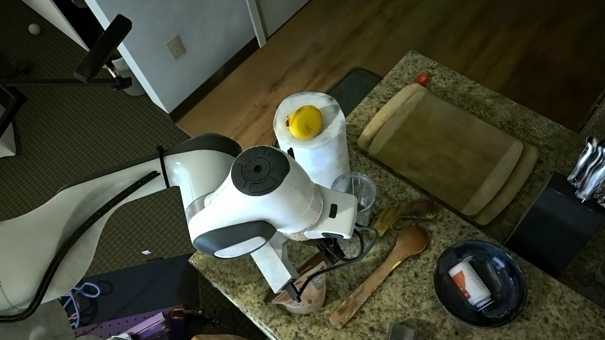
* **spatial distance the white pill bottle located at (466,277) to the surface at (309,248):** 35.8 cm
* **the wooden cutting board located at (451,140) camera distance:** 127.6 cm
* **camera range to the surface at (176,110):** 248.9 cm
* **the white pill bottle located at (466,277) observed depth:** 95.4 cm
